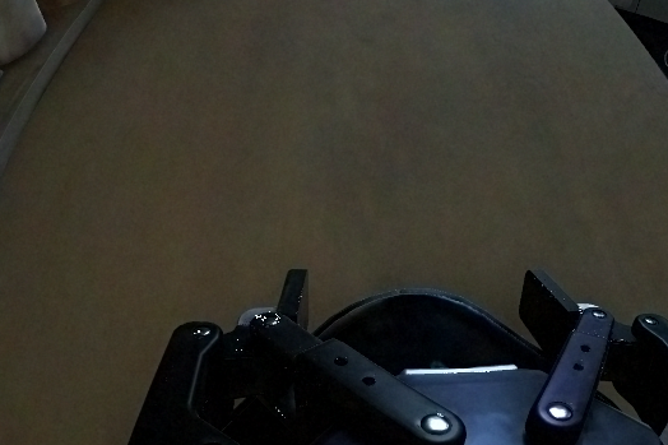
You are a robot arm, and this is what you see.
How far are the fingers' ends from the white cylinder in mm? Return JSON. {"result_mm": 377}
